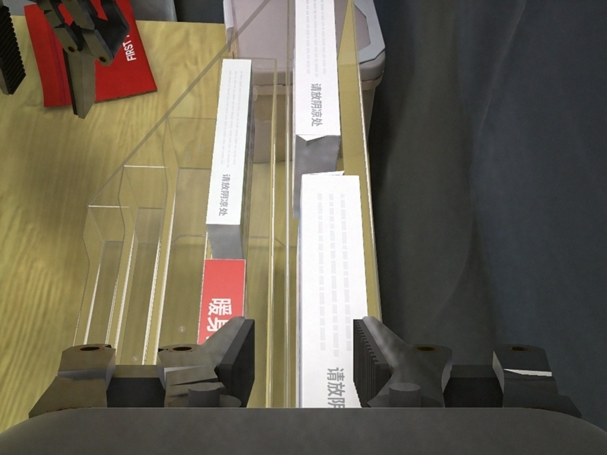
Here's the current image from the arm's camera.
So is the spot at x=47, y=288 further from the camera than 300 millimetres, would you say? (Y/N)
Answer:
Y
Compute the depth of the spot at x=125, y=66 in camera coordinates. Report lengths in millimetres. Just the number.
Answer:
768
Report the depth value at the spot at x=200, y=401. Report lengths in millimetres. Just the number.
Answer:
84
I want the depth gap: how far behind the spot at x=208, y=305 is the spot at x=47, y=225? Report lengths in millimetres. Just the number.
Answer:
329
What's the distance from my viewpoint to the spot at x=417, y=117? Report lengths in millimetres. Just the number.
Answer:
613
How far is the spot at x=594, y=357 from me, looking through this camera? Report lengths in millimetres. Just the number.
Answer:
176
